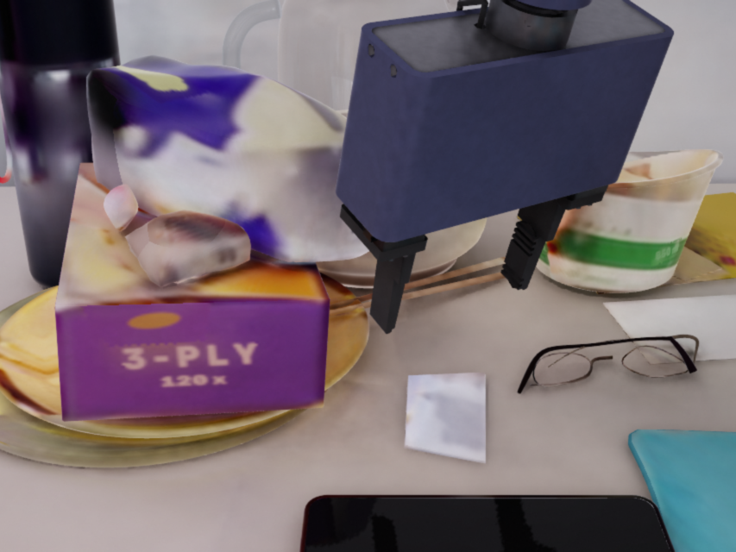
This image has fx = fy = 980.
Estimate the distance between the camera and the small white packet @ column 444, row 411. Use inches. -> 22 inches
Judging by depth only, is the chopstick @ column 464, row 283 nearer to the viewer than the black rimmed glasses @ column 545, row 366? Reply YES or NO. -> NO
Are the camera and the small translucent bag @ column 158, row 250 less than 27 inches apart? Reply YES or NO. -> YES
